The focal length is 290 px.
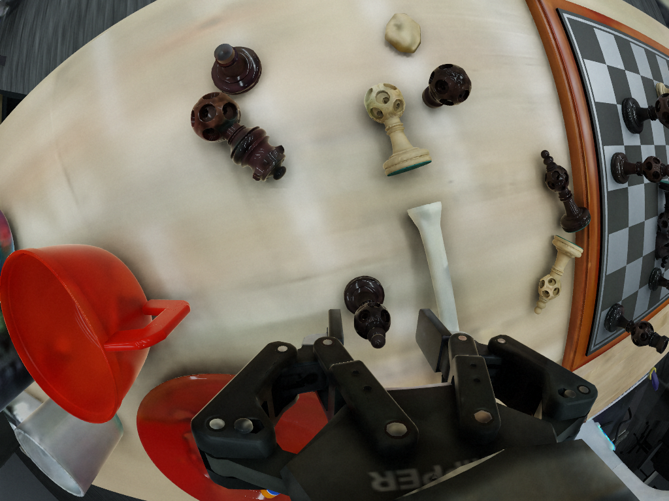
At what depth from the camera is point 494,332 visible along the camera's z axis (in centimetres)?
21.3

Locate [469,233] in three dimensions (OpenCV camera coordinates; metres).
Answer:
(0.098, -0.012, 0.193)

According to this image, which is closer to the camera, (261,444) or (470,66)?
(261,444)

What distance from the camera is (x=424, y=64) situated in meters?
0.17

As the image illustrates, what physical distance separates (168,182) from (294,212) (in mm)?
96

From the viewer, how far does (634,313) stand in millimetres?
199

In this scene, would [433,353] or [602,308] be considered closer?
[433,353]

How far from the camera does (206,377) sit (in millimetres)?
187

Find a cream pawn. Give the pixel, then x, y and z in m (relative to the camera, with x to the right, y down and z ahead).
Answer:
[383, 96], at (0.029, -0.091, 0.152)

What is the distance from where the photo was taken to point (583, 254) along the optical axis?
7.39 inches

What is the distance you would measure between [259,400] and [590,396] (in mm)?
115

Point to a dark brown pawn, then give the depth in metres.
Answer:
(228, 71), 0.147 metres

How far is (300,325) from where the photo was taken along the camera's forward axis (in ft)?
0.67

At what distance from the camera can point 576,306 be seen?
0.667 ft

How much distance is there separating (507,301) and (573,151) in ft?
0.46

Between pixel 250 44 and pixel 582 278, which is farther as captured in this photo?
pixel 582 278

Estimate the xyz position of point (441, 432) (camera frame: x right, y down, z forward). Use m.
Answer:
(0.030, 0.052, 0.067)

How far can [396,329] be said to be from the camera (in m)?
0.21

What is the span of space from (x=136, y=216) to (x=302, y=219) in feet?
0.42
